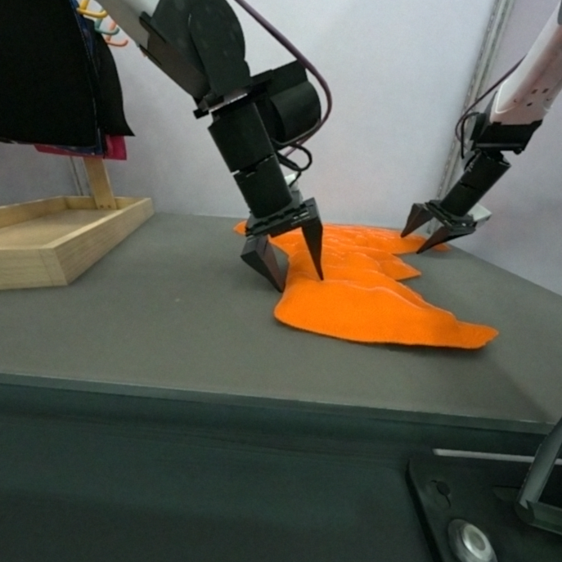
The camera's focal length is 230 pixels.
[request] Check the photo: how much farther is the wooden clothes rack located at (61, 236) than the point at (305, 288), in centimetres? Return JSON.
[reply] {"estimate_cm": 19.3}
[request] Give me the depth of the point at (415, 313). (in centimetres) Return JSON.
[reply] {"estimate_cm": 22.6}
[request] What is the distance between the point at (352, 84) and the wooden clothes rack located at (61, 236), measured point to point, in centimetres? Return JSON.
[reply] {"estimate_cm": 80.4}
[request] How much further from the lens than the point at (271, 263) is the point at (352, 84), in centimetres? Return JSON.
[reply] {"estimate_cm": 32.9}
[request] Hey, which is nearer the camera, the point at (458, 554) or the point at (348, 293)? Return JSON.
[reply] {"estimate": "point at (458, 554)"}
